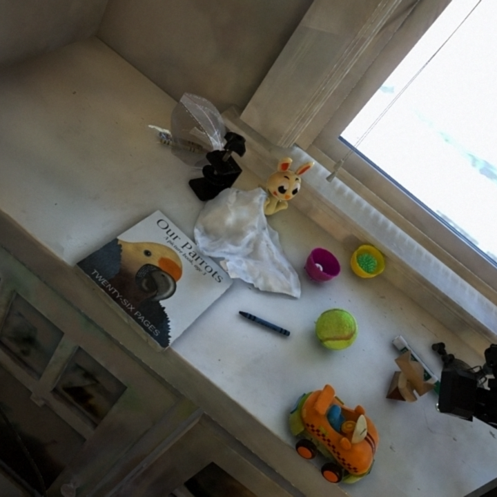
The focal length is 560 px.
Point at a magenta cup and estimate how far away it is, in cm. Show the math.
Pixel: (330, 268)
Edges: (312, 250), (330, 280)
Apparent span = sqrt((330 - 312)**2 + (280 - 250)**2) = 35 px
Real span ~ 5.7 cm
Distance from the camera = focal length * real span / apparent span = 560 * 5.7 / 35 = 91.2 cm
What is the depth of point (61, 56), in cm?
99.4
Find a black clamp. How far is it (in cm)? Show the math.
Pixel: (215, 181)
Edges: (199, 199), (242, 136)
Apparent span = sqrt((242 - 199)**2 + (199 - 136)**2) = 76 px
Real span ~ 12.9 cm
Distance from the camera = focal length * real span / apparent span = 560 * 12.9 / 76 = 95.1 cm
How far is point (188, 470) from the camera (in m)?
0.88
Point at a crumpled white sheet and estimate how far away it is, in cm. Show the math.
Pixel: (244, 250)
Edges: (221, 191), (257, 287)
Apparent span = sqrt((257 - 221)**2 + (287 - 191)**2) = 103 px
Real span ~ 17.2 cm
Distance from the camera = focal length * real span / apparent span = 560 * 17.2 / 103 = 93.5 cm
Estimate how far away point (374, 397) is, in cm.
84.7
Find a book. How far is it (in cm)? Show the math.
Pixel: (135, 282)
Edges: (114, 238), (197, 318)
Apparent span = sqrt((197 - 114)**2 + (318 - 238)**2) = 115 px
Real span ~ 15.9 cm
Distance from the camera = focal length * real span / apparent span = 560 * 15.9 / 115 = 77.4 cm
